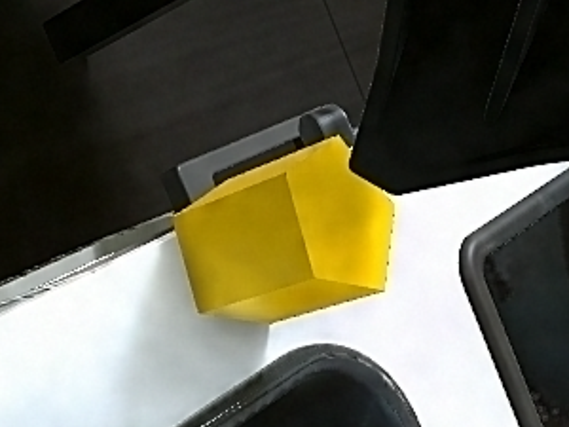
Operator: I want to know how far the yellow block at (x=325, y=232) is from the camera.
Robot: Maybe 11.2 inches.
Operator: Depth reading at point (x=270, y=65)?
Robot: It's about 48.4 inches away.
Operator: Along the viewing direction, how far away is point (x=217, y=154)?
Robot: Its depth is about 22.5 inches.
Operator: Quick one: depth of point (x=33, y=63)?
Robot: Roughly 39.8 inches.
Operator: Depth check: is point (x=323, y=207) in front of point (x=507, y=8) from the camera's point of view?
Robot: no
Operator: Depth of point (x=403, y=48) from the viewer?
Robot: That's 8.9 inches.
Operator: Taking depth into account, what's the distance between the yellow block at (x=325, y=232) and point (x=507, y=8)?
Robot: About 3.5 inches, straight-line.
